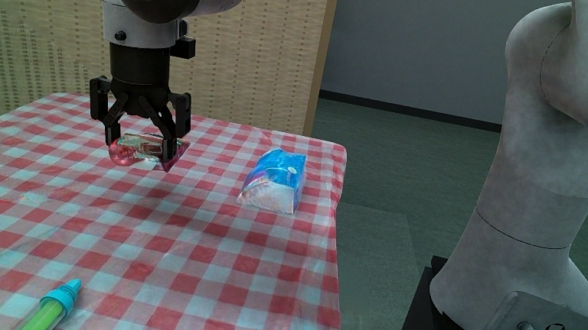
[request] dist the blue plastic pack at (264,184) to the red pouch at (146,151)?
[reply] 7.6 in
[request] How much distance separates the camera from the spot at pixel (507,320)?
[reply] 19.7 in
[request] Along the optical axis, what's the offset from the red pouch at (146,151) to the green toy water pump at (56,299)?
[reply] -6.7 in
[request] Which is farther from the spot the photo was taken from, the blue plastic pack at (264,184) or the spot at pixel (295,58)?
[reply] the spot at pixel (295,58)
